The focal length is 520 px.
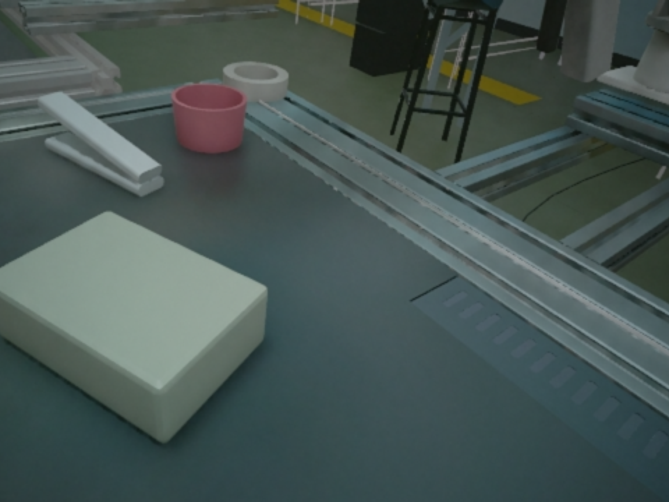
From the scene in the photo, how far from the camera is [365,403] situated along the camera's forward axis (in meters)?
0.228

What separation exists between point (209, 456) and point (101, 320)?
0.068 meters

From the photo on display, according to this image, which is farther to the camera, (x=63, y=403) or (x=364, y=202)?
(x=364, y=202)

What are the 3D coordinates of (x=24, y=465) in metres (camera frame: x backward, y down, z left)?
(-0.181, 0.078, 0.113)

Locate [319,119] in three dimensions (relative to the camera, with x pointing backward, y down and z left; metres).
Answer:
(-0.490, -0.125, 0.014)

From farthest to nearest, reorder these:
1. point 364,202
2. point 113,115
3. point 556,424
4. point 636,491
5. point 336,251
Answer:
point 113,115 → point 364,202 → point 336,251 → point 556,424 → point 636,491

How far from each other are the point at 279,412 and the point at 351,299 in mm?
84

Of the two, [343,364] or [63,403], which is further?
[343,364]

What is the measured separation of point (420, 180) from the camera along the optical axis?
0.403 metres

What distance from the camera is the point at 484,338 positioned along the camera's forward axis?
27.3 cm

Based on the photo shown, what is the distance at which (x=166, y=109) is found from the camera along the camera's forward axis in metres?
0.448

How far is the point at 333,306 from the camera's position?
0.903ft

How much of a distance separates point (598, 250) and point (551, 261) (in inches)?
1.70

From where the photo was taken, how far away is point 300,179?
0.381 meters

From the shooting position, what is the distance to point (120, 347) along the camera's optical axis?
0.610ft

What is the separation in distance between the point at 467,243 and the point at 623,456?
15.1 cm

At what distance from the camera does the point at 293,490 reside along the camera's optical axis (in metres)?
0.191
